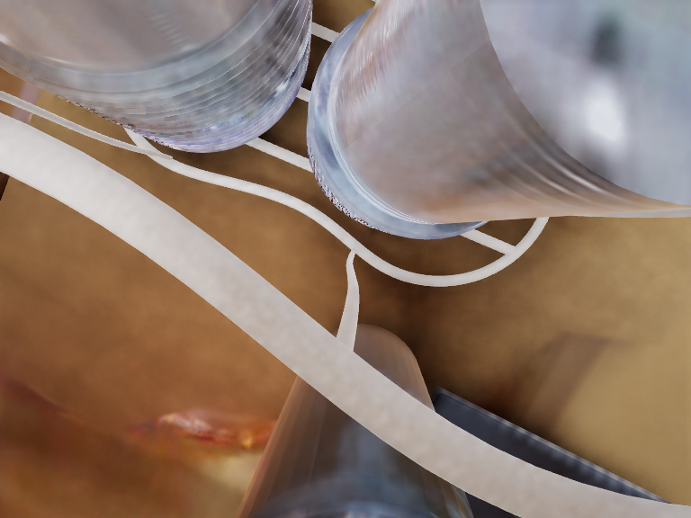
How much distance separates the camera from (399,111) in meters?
0.082

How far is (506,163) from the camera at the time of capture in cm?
6.3

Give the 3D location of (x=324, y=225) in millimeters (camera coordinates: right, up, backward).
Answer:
(-7, 12, -204)

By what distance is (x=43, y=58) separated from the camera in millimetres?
99

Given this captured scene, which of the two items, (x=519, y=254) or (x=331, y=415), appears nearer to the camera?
(x=331, y=415)

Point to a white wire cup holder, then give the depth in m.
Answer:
(224, 274), 0.039 m

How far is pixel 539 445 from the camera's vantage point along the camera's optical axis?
199 millimetres

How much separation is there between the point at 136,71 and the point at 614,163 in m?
0.084

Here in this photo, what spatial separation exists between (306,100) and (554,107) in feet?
0.528

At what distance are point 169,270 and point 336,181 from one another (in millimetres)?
114

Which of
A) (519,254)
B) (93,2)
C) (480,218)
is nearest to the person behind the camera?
(93,2)

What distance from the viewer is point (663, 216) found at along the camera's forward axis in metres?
0.121

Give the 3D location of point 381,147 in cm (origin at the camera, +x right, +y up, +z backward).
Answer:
(0.6, 1.9, -10.0)

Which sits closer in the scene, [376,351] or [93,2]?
[93,2]

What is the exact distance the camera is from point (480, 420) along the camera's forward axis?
0.199m

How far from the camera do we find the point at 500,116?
2.17 inches

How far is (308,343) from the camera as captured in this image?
1.55 inches
